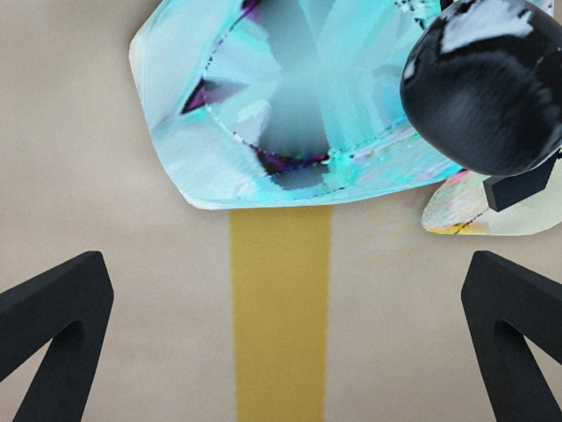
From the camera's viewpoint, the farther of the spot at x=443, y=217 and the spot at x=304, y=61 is the spot at x=443, y=217.
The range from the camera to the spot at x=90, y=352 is 8 cm.
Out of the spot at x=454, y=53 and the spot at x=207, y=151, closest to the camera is the spot at x=454, y=53.
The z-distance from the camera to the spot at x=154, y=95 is 17 cm.
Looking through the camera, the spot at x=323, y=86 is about 16 cm away.
